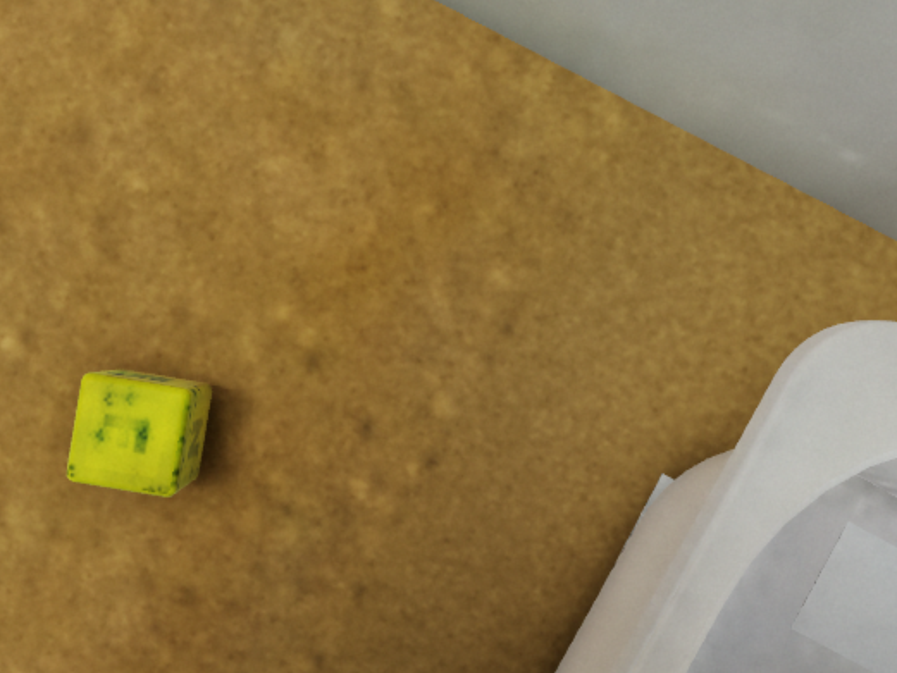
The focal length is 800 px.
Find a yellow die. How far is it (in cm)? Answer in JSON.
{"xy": [166, 420], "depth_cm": 26.1}
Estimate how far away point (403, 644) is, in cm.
29.7
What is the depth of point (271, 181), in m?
0.297
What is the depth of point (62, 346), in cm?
29.7
